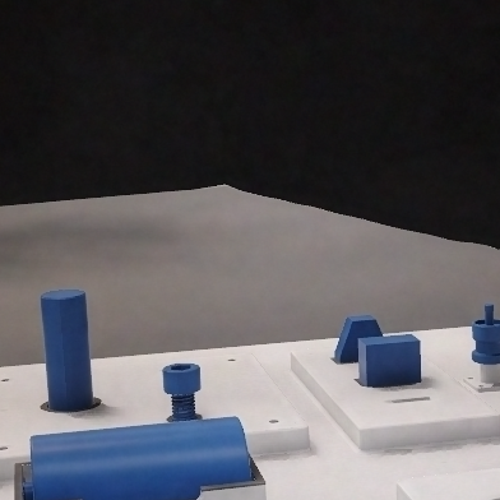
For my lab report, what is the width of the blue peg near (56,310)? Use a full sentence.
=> Side to side, the width of the blue peg near (56,310) is about 1.6 centimeters.
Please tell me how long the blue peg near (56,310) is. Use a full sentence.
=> The length of the blue peg near (56,310) is about 4.3 centimeters.
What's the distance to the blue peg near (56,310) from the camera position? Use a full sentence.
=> The range from the camera to the blue peg near (56,310) is 45.5 centimeters.
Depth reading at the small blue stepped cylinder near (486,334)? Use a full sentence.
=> The camera sees the small blue stepped cylinder near (486,334) at a depth of 49.7 centimeters.
